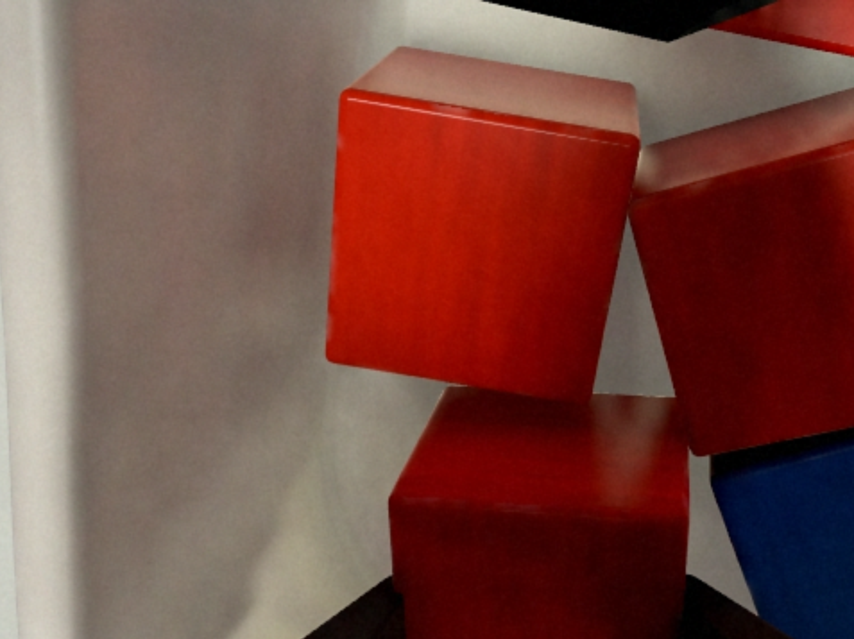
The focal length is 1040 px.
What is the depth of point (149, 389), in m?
0.107
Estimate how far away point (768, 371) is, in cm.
11.5
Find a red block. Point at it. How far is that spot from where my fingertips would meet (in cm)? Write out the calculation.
Where the fingertips would meet: pixel (541, 619), depth ≈ 12.8 cm
Red block: pixel (774, 221), depth ≈ 10.8 cm
Forward = object depth − fingertip depth = 10.8 − 12.8 = -2.0 cm
Right of the fingertips ≈ 2.4 cm
Down from the fingertips ≈ -4.5 cm
Distance = √(forward² + right² + down²) = √((-2.0)² + 2.4² + (-4.5)²) = 5.5 cm
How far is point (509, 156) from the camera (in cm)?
10.8
